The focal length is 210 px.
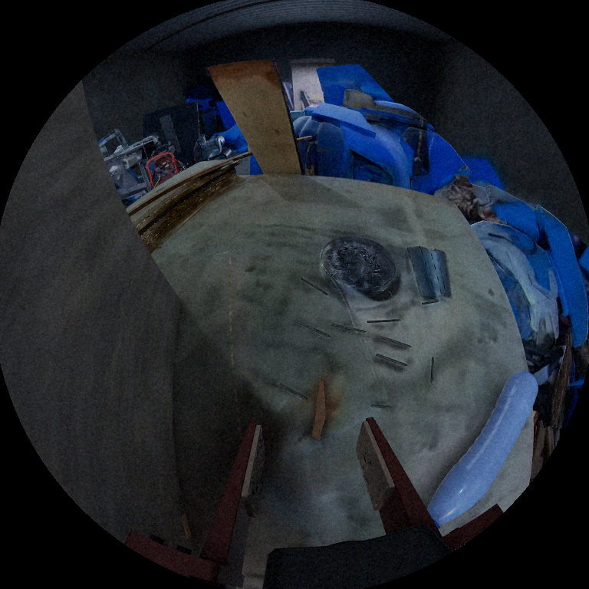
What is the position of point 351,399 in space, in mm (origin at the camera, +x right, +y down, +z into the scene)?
(63, 115, 204)

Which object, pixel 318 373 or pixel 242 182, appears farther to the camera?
pixel 242 182

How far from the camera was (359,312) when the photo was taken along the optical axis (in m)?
0.274

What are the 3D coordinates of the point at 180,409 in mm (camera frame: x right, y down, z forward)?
(-138, 139, 199)

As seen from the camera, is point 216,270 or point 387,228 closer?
point 216,270

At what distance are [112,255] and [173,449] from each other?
0.221 m

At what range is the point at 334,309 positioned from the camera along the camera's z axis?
280 millimetres

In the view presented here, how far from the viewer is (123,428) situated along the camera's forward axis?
0.354 feet

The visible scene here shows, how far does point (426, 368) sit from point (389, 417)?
0.263 ft

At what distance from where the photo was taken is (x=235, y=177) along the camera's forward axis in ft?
2.025

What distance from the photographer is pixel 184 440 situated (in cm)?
17.5

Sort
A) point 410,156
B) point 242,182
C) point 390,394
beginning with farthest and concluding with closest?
point 410,156, point 242,182, point 390,394

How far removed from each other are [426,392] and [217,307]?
30.4cm

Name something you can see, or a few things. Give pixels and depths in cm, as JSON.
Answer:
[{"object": "long brown wood strip", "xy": [164, 192], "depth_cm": 42.3}, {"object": "small silvery ridged strips", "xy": [433, 266], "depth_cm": 31.0}, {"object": "plywood board", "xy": [264, 126], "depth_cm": 43.1}, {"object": "small brown tapered block", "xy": [320, 417], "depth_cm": 18.7}]

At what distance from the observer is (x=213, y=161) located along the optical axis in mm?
585

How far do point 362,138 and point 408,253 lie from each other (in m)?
0.969

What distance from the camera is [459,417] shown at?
6.55 inches

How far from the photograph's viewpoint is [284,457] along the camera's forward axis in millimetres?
168
